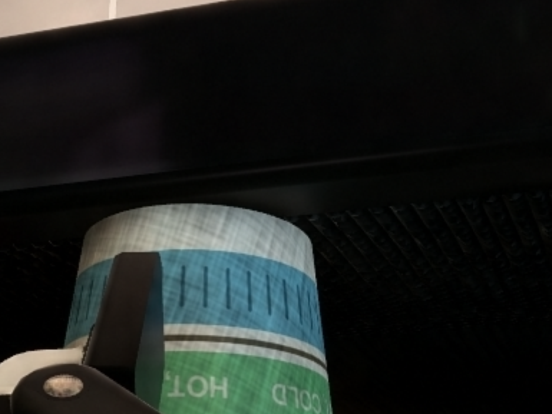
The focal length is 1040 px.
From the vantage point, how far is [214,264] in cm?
23.8

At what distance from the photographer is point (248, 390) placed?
226 mm

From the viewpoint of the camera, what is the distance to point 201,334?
9.00 inches

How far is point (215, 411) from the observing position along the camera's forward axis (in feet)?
0.724

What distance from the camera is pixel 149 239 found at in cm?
24.1

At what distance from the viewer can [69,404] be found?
110mm
